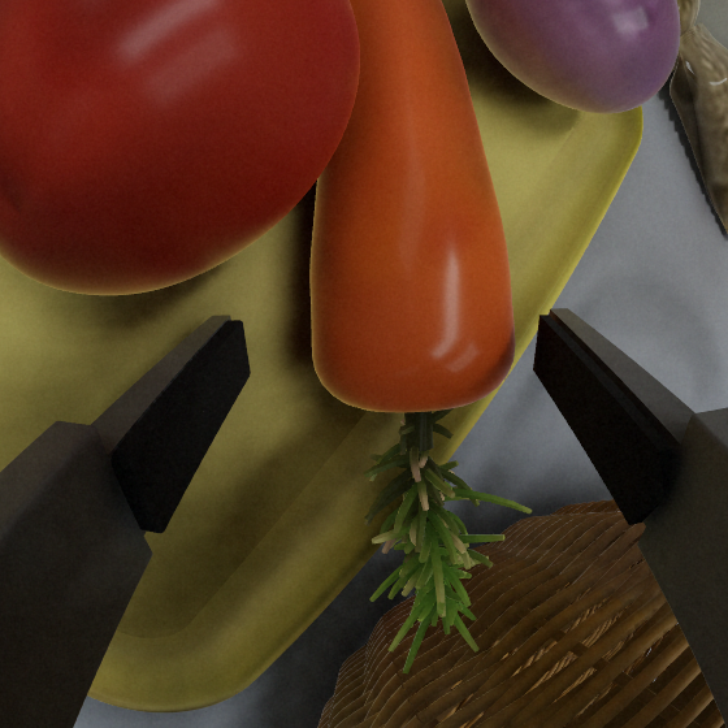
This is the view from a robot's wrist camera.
Looking at this frame, should the TCP go left to align with the purple onion near (x=571, y=47)?
a) Yes
b) No
b) No
Is the arm lined up on the point at (x=544, y=38), give or take 3 centimetres?
a) Yes
b) No
b) No
the point at (x=646, y=96) less than 7 centimetres from the end effector fingertips
a) No
b) Yes
a) No
Work out how the tool tip must move in its own frame to touch the point at (x=577, y=239).
a) 6 centimetres right, 1 centimetre up, 5 centimetres forward
b) 6 centimetres left, 1 centimetre up, 5 centimetres forward
a) 6 centimetres right, 1 centimetre up, 5 centimetres forward
In the end effector's frame, where vertically is the purple onion near (x=571, y=47) compared with the gripper's line of pointing?
a) 7 centimetres up
b) 7 centimetres down
a) 7 centimetres up
How far past the fingertips, in the pointing direction, is the purple onion near (x=571, y=47)?
a) 3 centimetres
b) 6 centimetres
a) 3 centimetres
